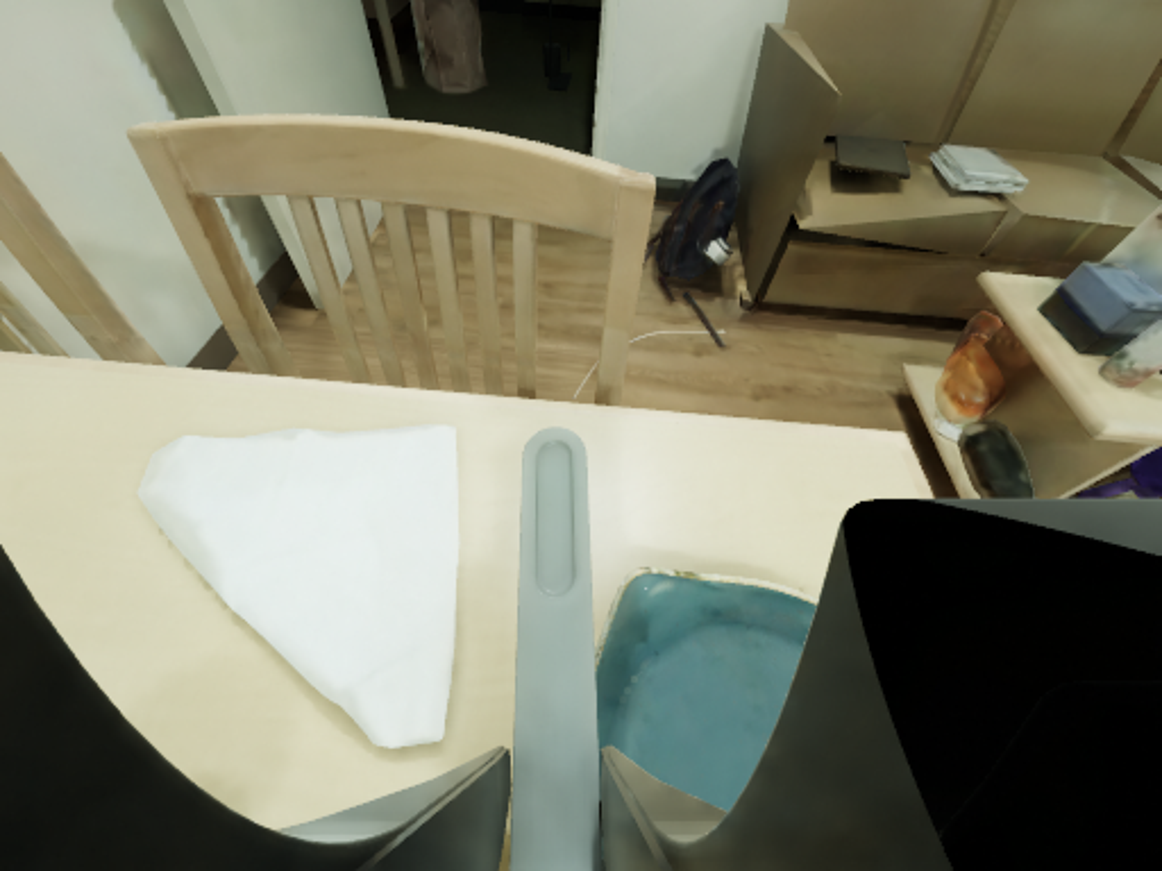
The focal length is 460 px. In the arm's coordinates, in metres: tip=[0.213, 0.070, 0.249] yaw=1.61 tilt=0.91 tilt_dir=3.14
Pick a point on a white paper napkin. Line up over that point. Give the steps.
White paper napkin: pixel (371, 620)
Where the gripper would land: (551, 773)
Offset right in the image ≈ -0.100 m
Offset up in the image ≈ 0.067 m
Image right, in the arm's axes = (cos(yaw), sin(yaw)) = (cos(1.61), sin(1.61)) = (-0.039, 0.999)
Image up, in the arm's axes = (-sin(yaw), cos(yaw)) = (-0.999, -0.039)
Move = offset right × image right + offset up × image up = -0.100 × (-0.039, 0.999) + 0.067 × (-0.999, -0.039) = (-0.063, -0.103) m
New position = tip + move = (0.213, 0.070) + (-0.063, -0.103) = (0.150, -0.033) m
Length of the move = √((-0.063)² + (-0.103)²) = 0.121 m
Lined up before the move (within 0.02 m)? 0.121 ≥ 0.02, so no
